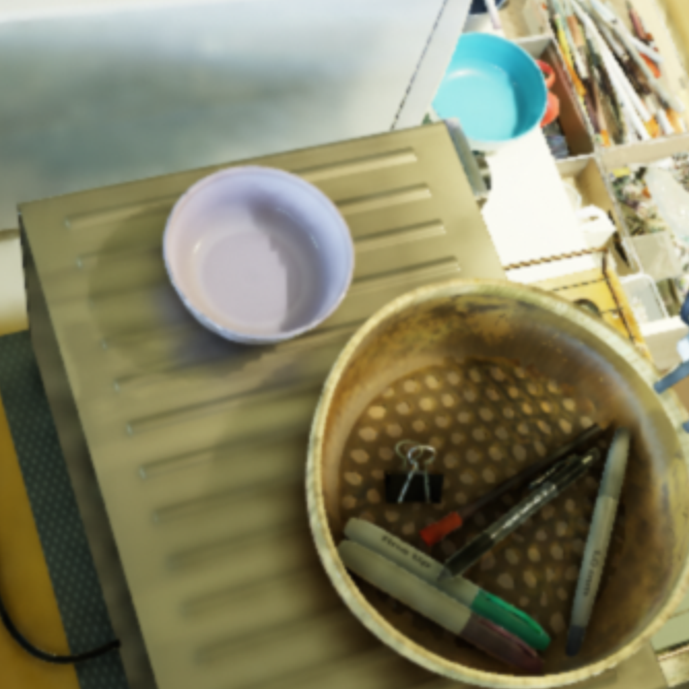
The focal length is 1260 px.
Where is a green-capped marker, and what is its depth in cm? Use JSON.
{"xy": [411, 566], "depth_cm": 74.4}
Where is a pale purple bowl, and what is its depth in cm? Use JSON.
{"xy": [291, 242], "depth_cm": 82.1}
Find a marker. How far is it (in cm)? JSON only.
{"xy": [506, 646], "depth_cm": 73.6}
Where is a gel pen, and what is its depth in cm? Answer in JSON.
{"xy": [461, 562], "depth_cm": 74.0}
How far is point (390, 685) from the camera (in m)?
0.742
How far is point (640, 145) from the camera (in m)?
1.405
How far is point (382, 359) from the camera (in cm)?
79.7
